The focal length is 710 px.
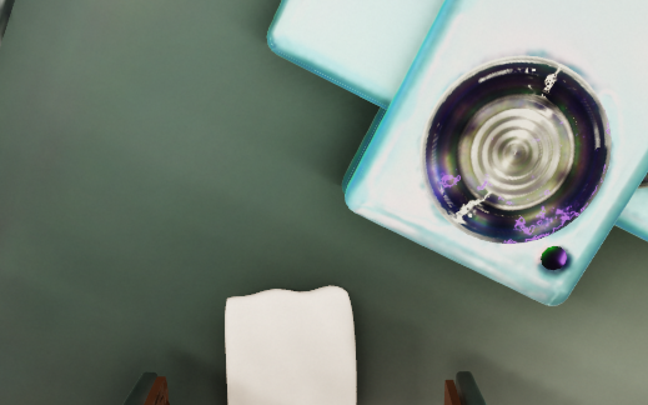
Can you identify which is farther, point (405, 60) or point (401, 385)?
point (401, 385)

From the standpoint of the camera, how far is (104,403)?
19.7 centimetres

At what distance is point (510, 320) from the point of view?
0.189 meters

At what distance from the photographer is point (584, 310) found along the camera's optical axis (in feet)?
0.616

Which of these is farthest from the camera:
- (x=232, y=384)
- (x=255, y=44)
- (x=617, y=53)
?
(x=232, y=384)

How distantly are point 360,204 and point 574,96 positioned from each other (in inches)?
1.93

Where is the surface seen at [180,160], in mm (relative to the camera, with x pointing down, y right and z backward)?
(-10, -36, -179)

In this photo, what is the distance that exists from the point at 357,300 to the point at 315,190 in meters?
0.032

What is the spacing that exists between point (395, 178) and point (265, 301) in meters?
0.055

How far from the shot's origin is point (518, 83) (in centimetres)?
14.4

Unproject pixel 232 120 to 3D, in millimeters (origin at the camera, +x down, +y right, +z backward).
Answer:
(-20, -22, -176)

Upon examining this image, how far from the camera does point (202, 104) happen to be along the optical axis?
0.175 meters

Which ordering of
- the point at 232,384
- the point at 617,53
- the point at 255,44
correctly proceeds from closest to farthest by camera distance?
1. the point at 617,53
2. the point at 255,44
3. the point at 232,384

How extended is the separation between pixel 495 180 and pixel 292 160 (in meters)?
0.053

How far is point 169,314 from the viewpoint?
0.623 feet

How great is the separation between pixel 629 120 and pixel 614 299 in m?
0.060

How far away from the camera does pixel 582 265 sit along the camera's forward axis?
155 mm

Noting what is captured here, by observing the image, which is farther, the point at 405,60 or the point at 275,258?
the point at 275,258

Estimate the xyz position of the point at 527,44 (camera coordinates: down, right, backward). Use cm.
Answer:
(-3.2, 4.1, -14.2)

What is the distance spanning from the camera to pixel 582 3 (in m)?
0.140

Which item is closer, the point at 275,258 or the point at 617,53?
the point at 617,53

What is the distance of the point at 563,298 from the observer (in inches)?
6.19

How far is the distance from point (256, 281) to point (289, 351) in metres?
0.020
